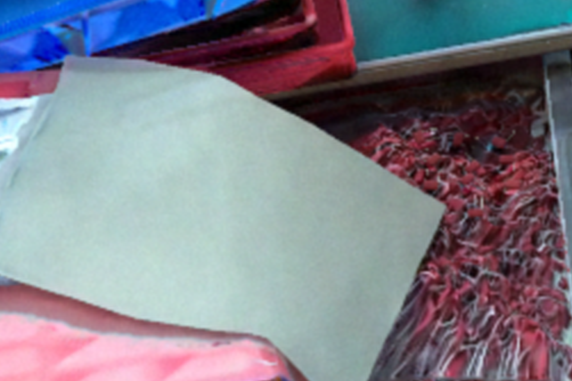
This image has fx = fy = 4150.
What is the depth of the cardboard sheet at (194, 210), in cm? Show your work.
Actual size ≈ 43.8 cm
Opposite edges: (27, 143), (405, 296)
Apparent size = √((405 - 27)² + (296 - 143)²) = 408 px
Distance = focal length · actual size / apparent size = 4150 · 43.8 / 408 = 445.5 cm
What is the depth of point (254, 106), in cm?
450.1
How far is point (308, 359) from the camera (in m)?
4.33
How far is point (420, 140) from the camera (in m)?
4.64
